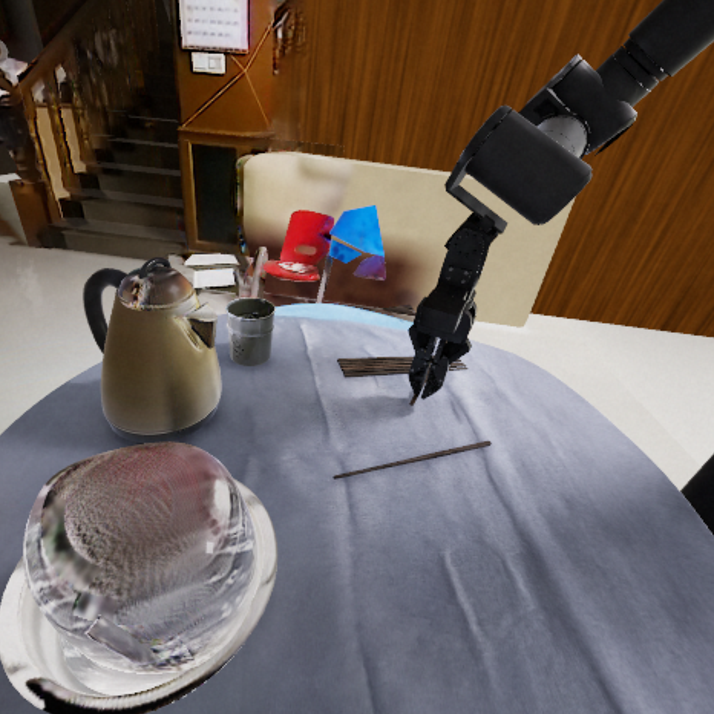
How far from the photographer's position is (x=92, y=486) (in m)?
0.258

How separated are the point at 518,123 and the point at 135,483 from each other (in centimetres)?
50.4

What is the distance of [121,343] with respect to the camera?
0.423m

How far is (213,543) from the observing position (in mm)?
245

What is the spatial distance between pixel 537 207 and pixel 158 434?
528 mm

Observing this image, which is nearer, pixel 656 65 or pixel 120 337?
pixel 120 337

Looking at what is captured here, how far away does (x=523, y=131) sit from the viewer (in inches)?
16.78

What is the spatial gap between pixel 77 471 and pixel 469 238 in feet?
1.496

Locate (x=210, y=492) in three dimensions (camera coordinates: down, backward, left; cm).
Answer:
(9.9, -27.4, 11.1)

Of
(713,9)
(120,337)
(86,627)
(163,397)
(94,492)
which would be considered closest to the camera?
(86,627)

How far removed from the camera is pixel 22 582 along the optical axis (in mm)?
259

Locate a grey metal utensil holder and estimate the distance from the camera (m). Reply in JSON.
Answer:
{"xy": [256, 331], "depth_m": 0.630}

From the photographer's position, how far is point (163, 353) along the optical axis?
1.427ft

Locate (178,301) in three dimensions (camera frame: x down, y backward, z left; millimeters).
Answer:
(-68, -432, 218)

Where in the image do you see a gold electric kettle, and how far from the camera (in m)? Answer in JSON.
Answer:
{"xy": [157, 397], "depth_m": 0.448}

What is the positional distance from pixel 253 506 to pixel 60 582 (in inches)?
6.49

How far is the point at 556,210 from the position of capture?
0.443 m

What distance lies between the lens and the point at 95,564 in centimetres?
21.5

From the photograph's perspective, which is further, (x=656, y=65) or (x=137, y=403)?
(x=656, y=65)
